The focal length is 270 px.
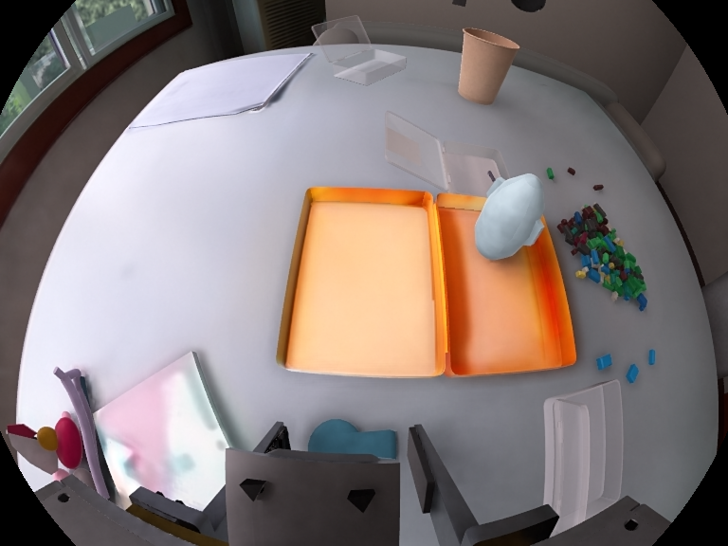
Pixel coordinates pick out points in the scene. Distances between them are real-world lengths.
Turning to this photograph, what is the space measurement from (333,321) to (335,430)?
0.216 ft

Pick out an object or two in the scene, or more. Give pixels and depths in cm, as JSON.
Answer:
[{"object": "clear plastic box", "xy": [346, 42], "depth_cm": 29.9}, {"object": "orange rectangular container", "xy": [349, 315], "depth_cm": 16.8}, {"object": "lavender curved toy", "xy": [80, 384], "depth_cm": 12.8}, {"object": "beige paper cup", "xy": [482, 85], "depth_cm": 26.3}, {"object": "pale rounded toy", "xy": [506, 207], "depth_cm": 13.7}]

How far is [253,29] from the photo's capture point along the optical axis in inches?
41.51

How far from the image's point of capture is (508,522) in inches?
1.67

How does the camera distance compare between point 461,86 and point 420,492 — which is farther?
point 461,86

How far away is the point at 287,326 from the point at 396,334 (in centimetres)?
6.7

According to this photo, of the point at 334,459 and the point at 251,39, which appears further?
the point at 251,39

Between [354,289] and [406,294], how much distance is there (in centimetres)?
3.3

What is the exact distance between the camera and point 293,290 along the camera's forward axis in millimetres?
172

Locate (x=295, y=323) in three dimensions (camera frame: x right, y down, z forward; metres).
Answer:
(-0.043, 0.032, 0.165)

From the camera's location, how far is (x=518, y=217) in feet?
0.442

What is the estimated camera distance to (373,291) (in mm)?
175

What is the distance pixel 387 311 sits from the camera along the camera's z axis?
0.554ft

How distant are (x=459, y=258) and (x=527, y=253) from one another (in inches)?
2.40

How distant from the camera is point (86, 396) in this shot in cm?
12.8

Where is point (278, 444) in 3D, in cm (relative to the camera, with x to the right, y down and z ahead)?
(-4.0, 8.0, 10.6)

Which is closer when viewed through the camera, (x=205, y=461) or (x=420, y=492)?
(x=420, y=492)

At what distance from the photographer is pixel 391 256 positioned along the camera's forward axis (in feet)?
0.610
